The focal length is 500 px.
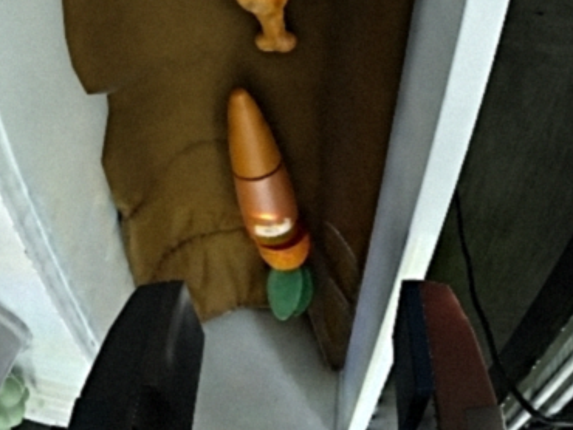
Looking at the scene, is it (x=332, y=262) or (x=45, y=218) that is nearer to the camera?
(x=45, y=218)

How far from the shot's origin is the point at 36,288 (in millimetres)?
200

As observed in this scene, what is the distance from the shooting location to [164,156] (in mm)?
288

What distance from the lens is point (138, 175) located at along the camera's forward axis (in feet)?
0.905

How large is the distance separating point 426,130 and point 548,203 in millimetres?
846

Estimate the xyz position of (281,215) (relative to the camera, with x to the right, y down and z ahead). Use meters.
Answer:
(-0.003, 0.000, 0.296)

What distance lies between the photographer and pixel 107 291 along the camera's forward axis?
26.7 cm

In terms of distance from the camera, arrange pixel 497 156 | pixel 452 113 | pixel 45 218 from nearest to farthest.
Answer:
pixel 452 113 < pixel 45 218 < pixel 497 156

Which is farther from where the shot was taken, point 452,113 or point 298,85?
point 298,85

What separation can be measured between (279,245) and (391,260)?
12.1 centimetres

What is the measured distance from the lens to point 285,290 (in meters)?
0.349

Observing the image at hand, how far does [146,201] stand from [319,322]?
0.173 m

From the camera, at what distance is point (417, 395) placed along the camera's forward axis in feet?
0.287

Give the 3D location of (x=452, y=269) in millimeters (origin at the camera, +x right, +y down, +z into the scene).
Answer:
(353, 120, 1020)

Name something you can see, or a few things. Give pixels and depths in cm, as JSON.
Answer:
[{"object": "orange carrot", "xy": [277, 221], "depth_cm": 29.8}]

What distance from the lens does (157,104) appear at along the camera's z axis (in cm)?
26.5

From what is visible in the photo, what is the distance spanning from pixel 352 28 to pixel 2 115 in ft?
0.511

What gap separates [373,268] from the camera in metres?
0.255
